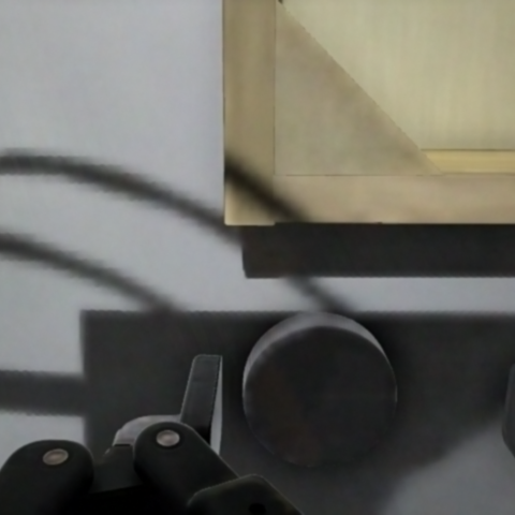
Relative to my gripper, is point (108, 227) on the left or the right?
left

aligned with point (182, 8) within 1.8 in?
no

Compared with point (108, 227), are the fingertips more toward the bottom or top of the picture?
bottom

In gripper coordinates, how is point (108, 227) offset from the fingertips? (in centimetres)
left: 6.6, up: 4.1, forward: 0.5

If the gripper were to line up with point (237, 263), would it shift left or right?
left

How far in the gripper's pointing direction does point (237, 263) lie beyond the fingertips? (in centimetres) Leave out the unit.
0.6

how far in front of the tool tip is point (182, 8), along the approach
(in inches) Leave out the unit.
0.3

